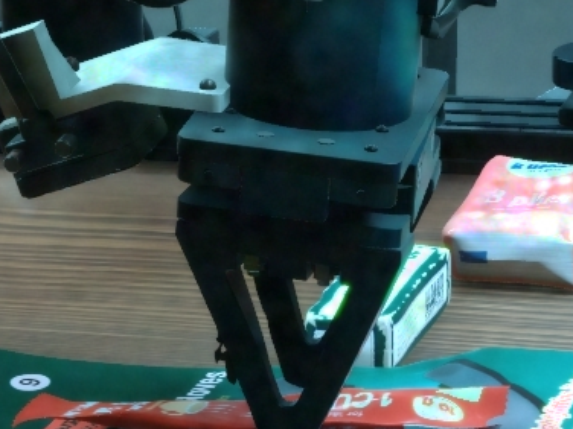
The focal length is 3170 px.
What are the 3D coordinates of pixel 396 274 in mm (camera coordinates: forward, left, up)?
(919, -32, -17)

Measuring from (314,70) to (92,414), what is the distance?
14.1 cm

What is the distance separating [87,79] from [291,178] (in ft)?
0.285

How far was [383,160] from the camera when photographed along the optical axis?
90.2cm

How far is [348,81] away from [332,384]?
0.304 ft

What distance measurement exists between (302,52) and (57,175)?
9.3 centimetres

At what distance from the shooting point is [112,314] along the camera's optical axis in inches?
45.96

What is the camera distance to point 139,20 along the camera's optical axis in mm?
1393

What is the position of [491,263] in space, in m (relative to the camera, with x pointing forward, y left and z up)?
(1.177, -0.076, -0.018)

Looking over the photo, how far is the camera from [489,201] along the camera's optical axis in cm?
120.3

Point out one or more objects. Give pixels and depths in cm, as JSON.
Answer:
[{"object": "red sachet", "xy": [400, 417], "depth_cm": 96.7}, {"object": "pink tissue pack", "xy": [570, 247], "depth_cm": 116.8}]

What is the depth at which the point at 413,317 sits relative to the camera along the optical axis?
111.1cm

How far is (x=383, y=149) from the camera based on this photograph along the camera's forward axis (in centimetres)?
91.2

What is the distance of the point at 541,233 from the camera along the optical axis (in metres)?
1.171

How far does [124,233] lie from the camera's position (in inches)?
49.99
